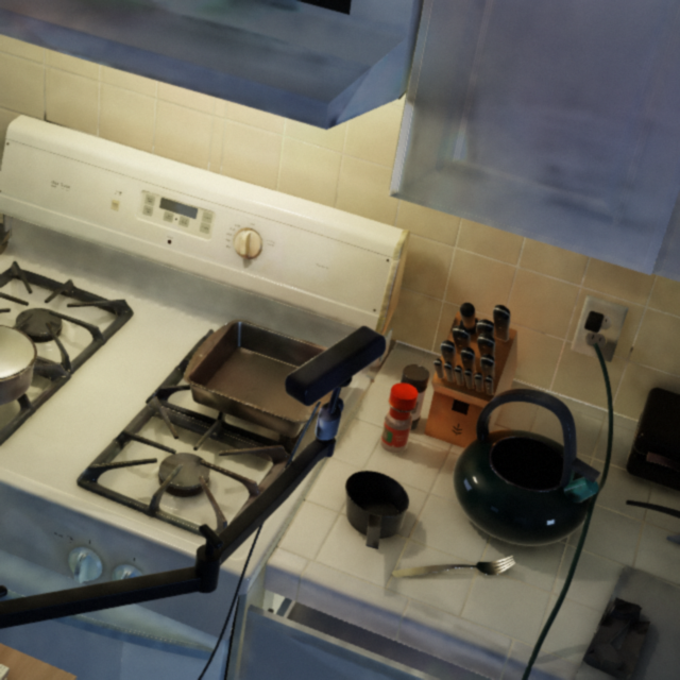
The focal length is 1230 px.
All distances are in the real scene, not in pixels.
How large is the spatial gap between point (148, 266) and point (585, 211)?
918 millimetres

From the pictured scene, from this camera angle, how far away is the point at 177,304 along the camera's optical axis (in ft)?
7.440

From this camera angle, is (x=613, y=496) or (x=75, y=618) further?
(x=613, y=496)

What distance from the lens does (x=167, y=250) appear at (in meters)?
2.160

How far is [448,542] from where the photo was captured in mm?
1851

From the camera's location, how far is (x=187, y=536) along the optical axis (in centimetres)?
179.3

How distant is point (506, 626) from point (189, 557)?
1.502ft

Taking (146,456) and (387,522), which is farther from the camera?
(146,456)

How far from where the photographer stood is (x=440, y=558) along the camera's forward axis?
1.821 metres

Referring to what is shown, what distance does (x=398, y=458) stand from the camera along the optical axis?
6.529ft

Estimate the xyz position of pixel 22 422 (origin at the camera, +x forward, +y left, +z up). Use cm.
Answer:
(194.0, 49.9, -13.0)

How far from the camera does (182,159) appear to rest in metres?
2.217

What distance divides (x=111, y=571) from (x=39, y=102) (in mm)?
922

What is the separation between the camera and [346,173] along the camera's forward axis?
6.923 ft

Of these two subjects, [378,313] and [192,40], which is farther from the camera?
[378,313]

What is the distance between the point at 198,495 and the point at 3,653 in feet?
1.237

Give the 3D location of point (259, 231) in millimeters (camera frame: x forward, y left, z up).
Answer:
(2106, 137, 186)
